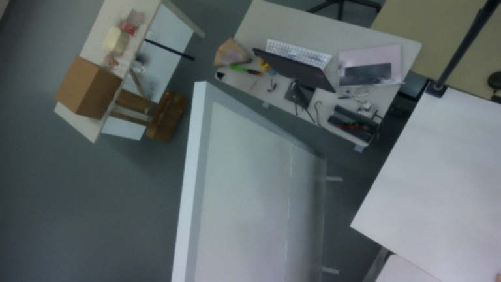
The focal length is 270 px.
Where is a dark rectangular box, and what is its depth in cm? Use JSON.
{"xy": [342, 120], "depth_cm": 142.4}
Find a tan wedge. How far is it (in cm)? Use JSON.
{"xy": [234, 55], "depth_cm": 177.3}
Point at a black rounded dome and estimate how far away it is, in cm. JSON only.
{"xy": [494, 81], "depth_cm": 122.1}
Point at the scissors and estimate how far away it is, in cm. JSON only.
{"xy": [341, 98], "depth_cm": 148.4}
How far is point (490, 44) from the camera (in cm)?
127.3
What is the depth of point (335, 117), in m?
1.441
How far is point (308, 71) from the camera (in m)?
1.132
